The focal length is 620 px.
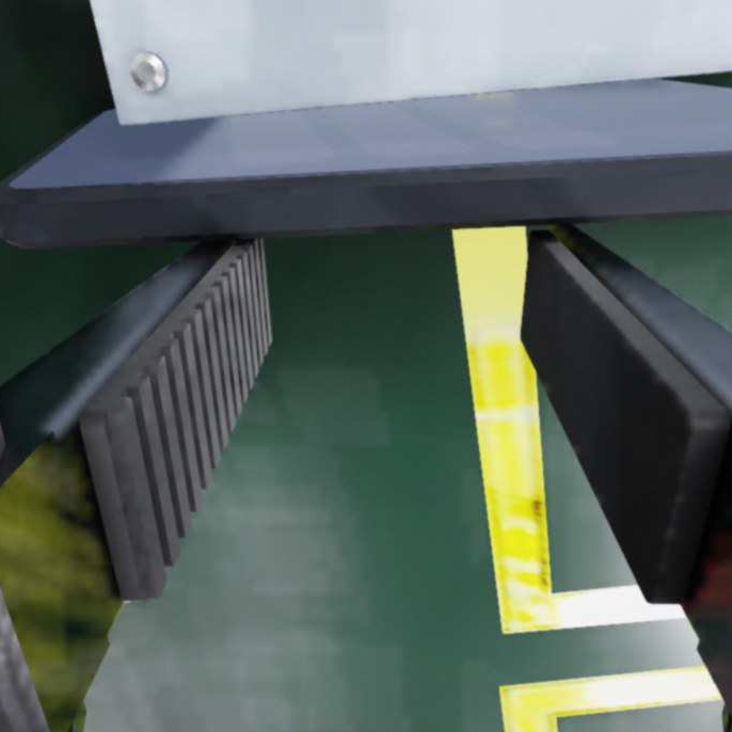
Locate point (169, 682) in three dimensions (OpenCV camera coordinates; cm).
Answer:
(-8.9, 14.3, 28.6)

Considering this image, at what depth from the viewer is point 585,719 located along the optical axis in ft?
0.937

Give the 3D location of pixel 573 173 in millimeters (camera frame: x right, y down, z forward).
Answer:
(29, -27, 87)

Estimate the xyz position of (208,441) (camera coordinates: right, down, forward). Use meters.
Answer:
(-0.019, 0.009, 0.076)

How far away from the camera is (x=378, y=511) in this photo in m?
0.240

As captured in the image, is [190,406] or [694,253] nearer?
[190,406]

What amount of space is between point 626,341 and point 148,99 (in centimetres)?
8.1

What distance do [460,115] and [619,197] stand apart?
0.169ft

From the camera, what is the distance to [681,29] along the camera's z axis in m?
0.091

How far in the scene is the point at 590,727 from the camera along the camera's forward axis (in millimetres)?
288

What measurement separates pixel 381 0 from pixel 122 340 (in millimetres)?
65

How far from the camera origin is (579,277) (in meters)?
0.080

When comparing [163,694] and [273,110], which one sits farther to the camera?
[163,694]

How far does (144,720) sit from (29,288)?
21.4 cm

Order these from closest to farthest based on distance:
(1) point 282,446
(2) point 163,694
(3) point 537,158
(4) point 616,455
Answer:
1. (4) point 616,455
2. (3) point 537,158
3. (1) point 282,446
4. (2) point 163,694

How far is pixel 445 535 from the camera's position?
0.243 metres

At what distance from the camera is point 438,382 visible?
0.215m

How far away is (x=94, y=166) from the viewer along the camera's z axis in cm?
10.5

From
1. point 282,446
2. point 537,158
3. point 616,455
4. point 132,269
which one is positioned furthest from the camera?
point 282,446

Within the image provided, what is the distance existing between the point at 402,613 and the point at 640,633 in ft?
0.329

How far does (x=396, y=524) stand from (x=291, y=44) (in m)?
0.186

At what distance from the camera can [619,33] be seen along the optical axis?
0.300 feet

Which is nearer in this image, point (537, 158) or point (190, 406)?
point (190, 406)
